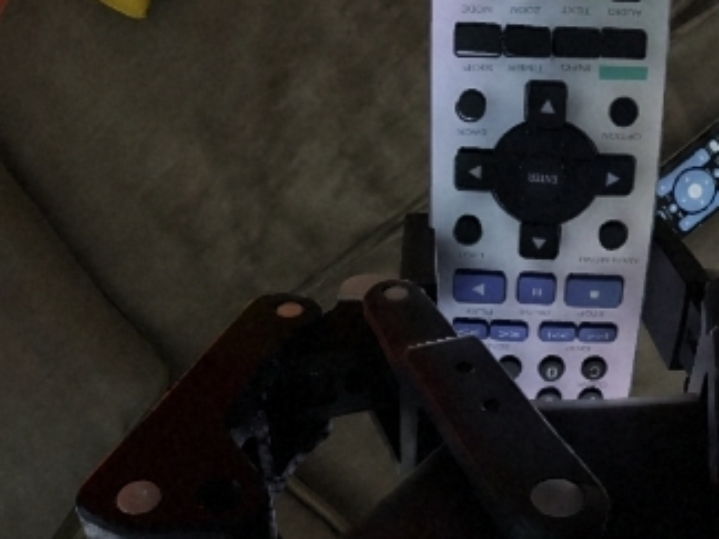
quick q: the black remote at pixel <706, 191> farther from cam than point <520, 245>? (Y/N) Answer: Y
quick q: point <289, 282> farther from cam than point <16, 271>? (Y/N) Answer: Y
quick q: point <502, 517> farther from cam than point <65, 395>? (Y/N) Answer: N
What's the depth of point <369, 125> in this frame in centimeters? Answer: 41.2 centimetres
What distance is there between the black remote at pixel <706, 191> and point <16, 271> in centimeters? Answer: 40.7 centimetres
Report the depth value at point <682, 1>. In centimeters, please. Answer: 37.7 centimetres
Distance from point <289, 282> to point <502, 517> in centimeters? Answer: 40.7 centimetres
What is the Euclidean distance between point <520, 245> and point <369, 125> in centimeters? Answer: 27.4 centimetres
